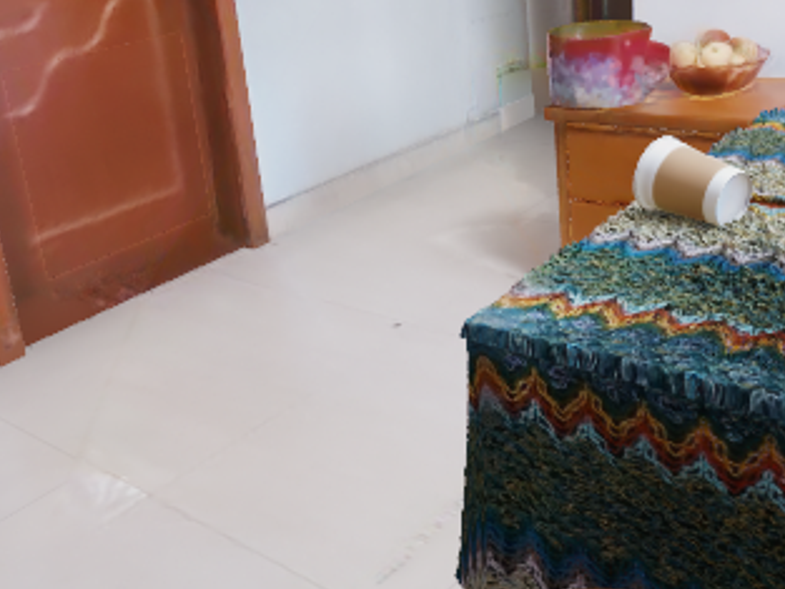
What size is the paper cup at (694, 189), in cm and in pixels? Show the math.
Physical size: about 10.6 cm
Endpoints: (638, 162), (744, 213)
Size in pixels = sqrt((744 - 638)^2 + (213 - 162)^2) = 118 px
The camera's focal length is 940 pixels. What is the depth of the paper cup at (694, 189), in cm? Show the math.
Distance from the camera = focal length * physical size / size in pixels = 940 * 10.6 / 118 = 84.4 cm
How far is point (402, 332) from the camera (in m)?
2.310
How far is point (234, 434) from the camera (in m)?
1.942
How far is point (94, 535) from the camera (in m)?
1.673
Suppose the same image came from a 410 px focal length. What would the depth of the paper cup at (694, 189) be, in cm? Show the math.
Distance from the camera = focal length * physical size / size in pixels = 410 * 10.6 / 118 = 36.8 cm
